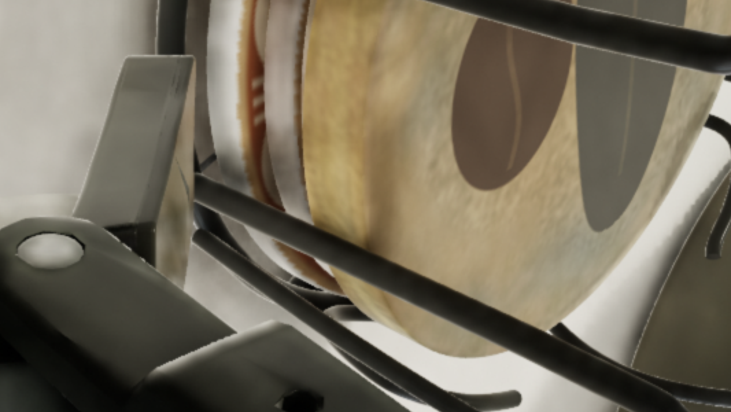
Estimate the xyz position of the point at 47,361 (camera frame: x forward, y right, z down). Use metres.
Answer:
(0.103, -0.022, 0.011)

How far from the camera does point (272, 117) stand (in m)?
0.182

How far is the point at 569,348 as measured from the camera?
6.23 inches

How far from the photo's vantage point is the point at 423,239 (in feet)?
0.597

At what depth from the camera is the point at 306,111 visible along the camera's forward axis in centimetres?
16.9

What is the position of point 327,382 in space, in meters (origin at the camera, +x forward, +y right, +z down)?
(0.092, -0.002, 0.011)

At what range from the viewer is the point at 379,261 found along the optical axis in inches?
6.76

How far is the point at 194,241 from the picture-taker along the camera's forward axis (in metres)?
0.196

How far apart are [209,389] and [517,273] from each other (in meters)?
0.119

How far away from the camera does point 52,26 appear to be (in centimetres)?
17.4

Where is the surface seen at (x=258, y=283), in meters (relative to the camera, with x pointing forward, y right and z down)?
(0.189, -0.014, 0.010)

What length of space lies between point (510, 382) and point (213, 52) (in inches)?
5.89

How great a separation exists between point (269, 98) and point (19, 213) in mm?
59

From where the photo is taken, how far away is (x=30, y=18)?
0.561ft

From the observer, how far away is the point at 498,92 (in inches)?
7.23
